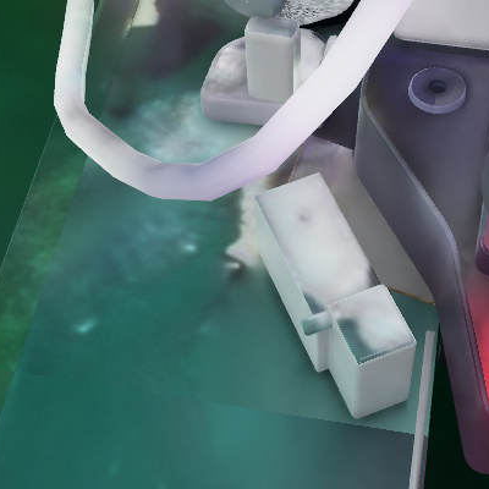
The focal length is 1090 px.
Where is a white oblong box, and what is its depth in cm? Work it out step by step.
Pixel: (350, 295)
Edges: (274, 188), (393, 405)
Span in the image = √((393 - 274)² + (405 - 188)²) = 247 px
Physical span ≈ 17.4 cm
Depth = focal length · physical span / span in the image = 1090 · 17.4 / 247 = 76.8 cm
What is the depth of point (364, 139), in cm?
83.8
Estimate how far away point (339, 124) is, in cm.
92.1
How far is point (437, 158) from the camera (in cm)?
78.6
